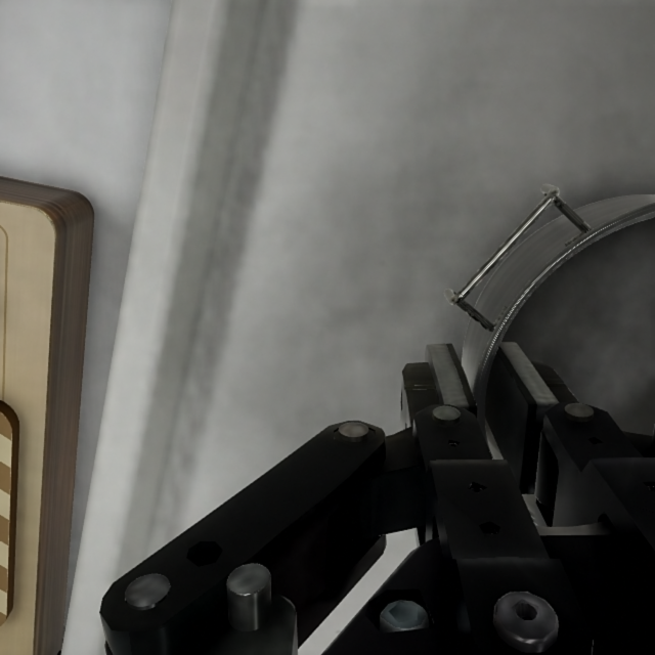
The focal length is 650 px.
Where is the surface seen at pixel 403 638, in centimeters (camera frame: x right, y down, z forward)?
(0.9, 3.7, 7.7)

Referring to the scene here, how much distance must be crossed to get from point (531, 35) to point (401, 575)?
0.469 feet

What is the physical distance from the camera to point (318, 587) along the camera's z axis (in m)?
0.108

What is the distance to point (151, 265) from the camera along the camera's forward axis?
0.164 meters

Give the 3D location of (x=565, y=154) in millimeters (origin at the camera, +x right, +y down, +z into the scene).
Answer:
(66, -48, 178)

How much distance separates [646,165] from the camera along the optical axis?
0.179m

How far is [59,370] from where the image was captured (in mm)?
187

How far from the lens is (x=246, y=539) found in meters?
0.093

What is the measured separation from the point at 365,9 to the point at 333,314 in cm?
8.4

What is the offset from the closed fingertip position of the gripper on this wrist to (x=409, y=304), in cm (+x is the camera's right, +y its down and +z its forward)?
(-1.2, -2.0, 2.5)

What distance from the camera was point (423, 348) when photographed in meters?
0.199

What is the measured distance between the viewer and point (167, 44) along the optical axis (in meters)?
0.147

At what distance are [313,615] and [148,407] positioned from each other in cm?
9.0

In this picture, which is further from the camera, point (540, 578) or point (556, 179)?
point (556, 179)

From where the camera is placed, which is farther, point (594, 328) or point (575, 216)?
point (594, 328)

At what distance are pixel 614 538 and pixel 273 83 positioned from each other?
0.136 m

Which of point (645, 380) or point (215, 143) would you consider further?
point (645, 380)

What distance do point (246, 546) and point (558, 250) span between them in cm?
10.0

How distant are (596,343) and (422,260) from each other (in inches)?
2.16

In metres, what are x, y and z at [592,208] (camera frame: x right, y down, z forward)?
(0.066, -0.030, 0.162)

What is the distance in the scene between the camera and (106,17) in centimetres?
17.3

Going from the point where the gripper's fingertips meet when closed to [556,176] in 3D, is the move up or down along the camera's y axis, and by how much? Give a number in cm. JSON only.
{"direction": "up", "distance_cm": 5.6}

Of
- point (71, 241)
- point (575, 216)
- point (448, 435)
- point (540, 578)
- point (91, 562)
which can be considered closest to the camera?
point (540, 578)

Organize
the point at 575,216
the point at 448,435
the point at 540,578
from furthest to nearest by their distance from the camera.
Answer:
the point at 575,216 → the point at 448,435 → the point at 540,578

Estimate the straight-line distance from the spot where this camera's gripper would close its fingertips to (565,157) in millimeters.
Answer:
68

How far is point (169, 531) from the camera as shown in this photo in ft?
0.734

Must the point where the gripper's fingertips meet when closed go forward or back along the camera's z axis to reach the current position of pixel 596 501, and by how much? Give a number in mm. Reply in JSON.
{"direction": "back", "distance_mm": 70}
